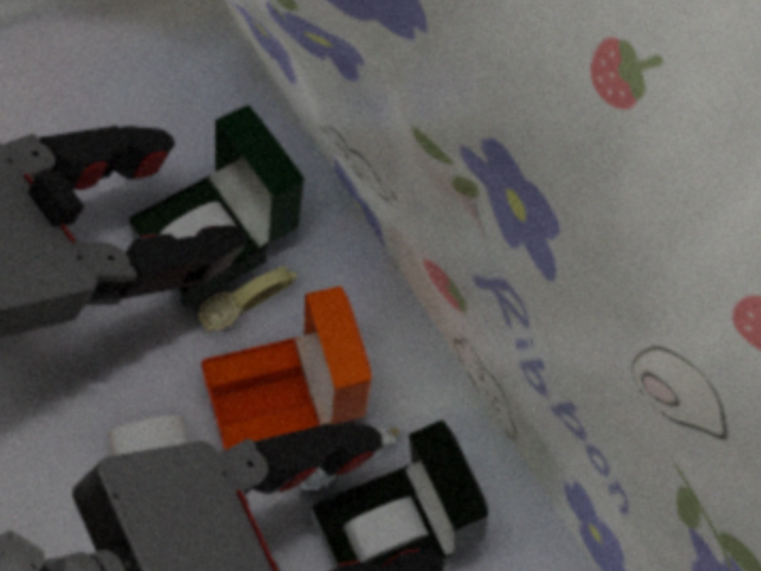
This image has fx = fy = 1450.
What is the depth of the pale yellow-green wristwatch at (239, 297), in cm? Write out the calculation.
True size ~ 10.4 cm
Edge pixels: (202, 324), (286, 266)
Size in the image = sqrt((286 - 202)**2 + (324 - 266)**2) = 102 px
Distance = focal length * true size / size in the image = 1450 * 10.4 / 102 = 147.8 cm
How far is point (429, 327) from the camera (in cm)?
153.5
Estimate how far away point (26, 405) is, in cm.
142.0
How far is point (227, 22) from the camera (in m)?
1.62
